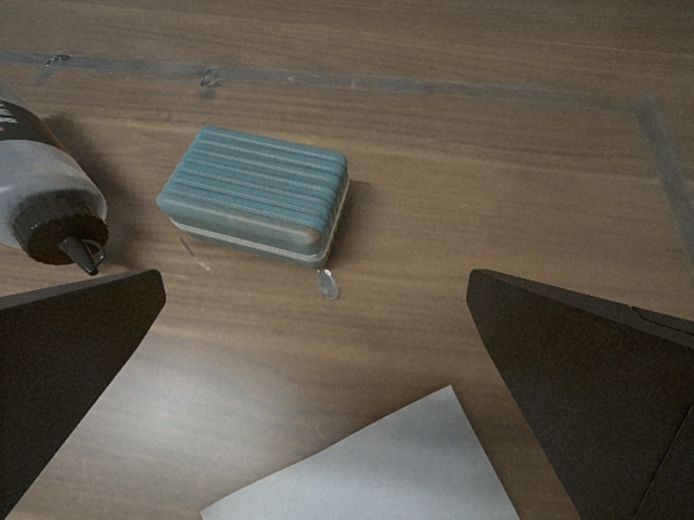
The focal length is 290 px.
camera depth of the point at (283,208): 17.8 centimeters.
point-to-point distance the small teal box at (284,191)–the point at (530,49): 32.3 centimeters.
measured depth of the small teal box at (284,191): 18.2 centimeters.
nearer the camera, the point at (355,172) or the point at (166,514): The point at (166,514).
